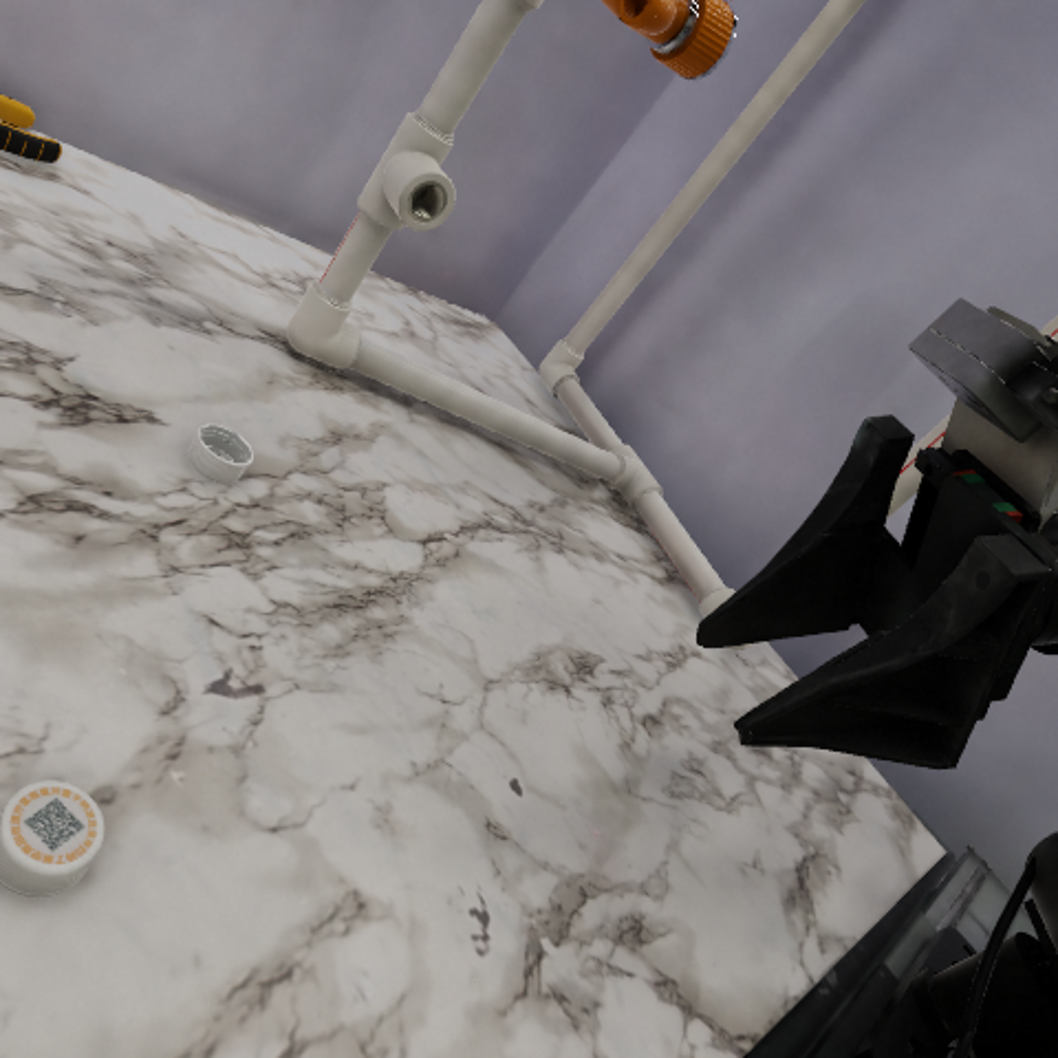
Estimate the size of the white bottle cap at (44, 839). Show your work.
Actual span ≈ 2.9 cm
Endpoints: (0, 810), (87, 868)
Apparent span = √((87 - 0)² + (868 - 810)²) = 105 px
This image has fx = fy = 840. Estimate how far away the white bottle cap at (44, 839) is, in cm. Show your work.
Distance from the camera = focal length · actual span / apparent span = 840 · 2.9 / 105 = 23.2 cm
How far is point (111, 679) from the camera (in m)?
0.305
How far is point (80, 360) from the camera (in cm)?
43.7
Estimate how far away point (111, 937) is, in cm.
24.1
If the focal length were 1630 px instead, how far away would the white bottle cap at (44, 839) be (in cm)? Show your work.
Distance from the camera = focal length · actual span / apparent span = 1630 · 2.9 / 105 = 45.0 cm
